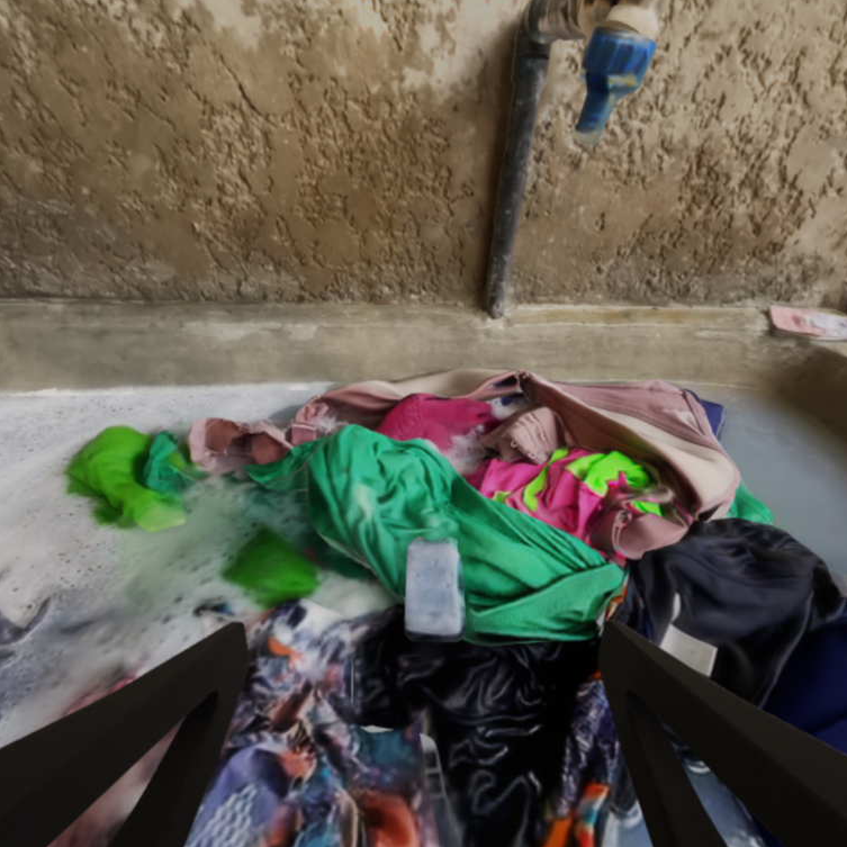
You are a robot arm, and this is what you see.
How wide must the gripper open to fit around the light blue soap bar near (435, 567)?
1.3 in
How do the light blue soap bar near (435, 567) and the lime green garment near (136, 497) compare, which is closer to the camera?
the light blue soap bar
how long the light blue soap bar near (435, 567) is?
2.3 in
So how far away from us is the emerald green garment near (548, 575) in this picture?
10.0 in
